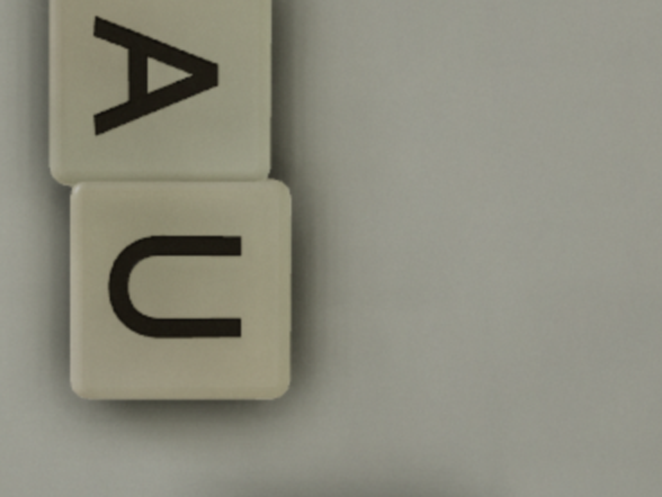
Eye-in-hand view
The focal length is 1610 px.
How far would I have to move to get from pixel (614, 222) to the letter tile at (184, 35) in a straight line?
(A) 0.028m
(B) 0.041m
B
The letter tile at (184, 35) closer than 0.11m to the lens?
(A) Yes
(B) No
B
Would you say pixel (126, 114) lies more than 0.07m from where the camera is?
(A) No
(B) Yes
B
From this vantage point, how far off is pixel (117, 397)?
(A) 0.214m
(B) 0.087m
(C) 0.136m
C
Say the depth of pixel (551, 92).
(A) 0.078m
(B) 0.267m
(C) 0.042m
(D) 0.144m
D
